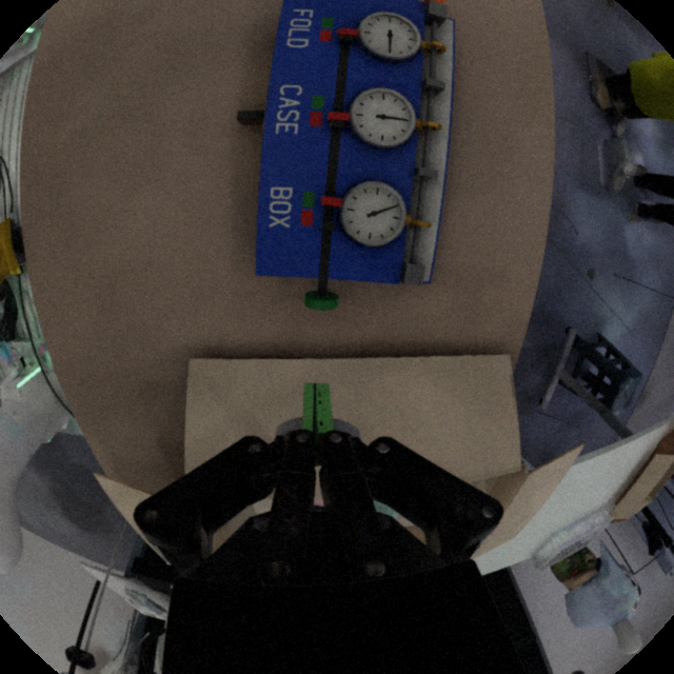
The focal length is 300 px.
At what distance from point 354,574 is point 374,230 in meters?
0.20

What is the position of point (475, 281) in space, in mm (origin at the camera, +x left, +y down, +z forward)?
(-137, -55, 273)

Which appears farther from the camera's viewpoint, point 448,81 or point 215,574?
point 448,81

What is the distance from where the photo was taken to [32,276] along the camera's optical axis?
220 mm

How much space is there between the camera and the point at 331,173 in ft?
0.60

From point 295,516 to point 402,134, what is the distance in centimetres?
22.1

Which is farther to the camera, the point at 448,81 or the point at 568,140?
the point at 568,140

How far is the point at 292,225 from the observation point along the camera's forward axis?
0.648 ft

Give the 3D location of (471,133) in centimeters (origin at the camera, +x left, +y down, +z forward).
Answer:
(-12.2, -18.5, 21.0)

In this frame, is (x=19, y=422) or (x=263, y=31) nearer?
(x=263, y=31)

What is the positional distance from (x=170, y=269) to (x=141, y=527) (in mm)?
234

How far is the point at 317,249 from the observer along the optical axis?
0.21m

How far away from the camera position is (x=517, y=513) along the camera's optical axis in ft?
1.02

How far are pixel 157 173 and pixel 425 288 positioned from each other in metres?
0.27

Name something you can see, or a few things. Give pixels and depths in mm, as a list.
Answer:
- round white dial (375,209): 193 mm

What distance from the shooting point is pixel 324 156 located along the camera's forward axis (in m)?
0.18

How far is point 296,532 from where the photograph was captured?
0.236 feet

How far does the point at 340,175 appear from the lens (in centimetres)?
18.5
